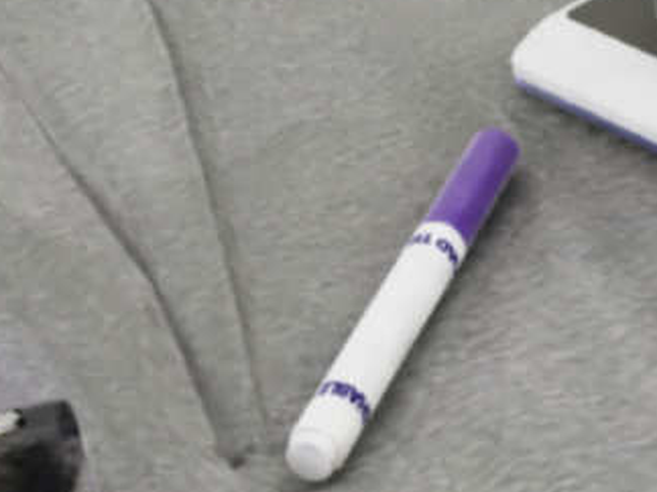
The picture puts point (88,377) at a depth of seven hundred sixty-one millimetres.
The picture puts the white marker @ (403,293) at a depth of seven hundred sixty millimetres.
The range from the camera to point (53,123) is eight hundred ninety-three millimetres.
The z-distance from the camera to point (535,429) is seven hundred fourteen millimetres.
